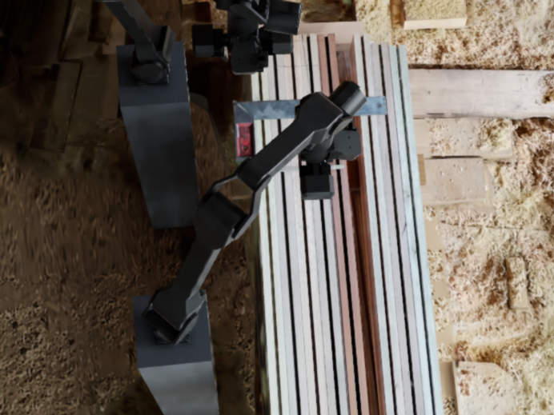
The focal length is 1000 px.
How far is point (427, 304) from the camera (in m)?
1.97
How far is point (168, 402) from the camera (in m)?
2.38
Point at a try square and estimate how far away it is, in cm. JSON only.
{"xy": [243, 125], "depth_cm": 204.8}
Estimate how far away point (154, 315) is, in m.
1.83
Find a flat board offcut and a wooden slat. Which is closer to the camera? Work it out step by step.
Flat board offcut: pixel (471, 381), depth ≈ 214.2 cm
Wooden slat: pixel (276, 393), depth ≈ 189.5 cm
Depths: 189.5 < 214.2
Closer: wooden slat
